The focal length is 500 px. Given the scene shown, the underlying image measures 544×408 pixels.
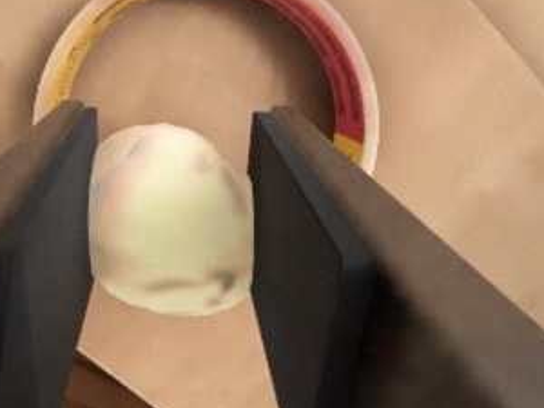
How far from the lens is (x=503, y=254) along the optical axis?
0.176 m

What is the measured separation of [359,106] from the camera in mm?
131

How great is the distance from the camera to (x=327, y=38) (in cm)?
13.0

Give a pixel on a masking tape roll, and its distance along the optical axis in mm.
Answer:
[349,118], 141 mm

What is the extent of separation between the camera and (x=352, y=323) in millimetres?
46

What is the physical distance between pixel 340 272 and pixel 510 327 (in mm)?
13

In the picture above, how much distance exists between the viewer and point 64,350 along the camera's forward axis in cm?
5.9

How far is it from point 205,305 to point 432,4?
0.362ft

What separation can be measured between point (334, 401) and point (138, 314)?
0.121 metres

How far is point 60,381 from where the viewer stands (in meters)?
0.057

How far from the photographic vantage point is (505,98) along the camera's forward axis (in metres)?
0.161

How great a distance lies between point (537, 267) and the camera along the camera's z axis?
0.180 m

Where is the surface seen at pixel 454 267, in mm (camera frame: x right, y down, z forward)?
(13, 5, 42)

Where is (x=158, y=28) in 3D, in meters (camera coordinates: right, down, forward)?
(-0.032, -0.049, 0.135)
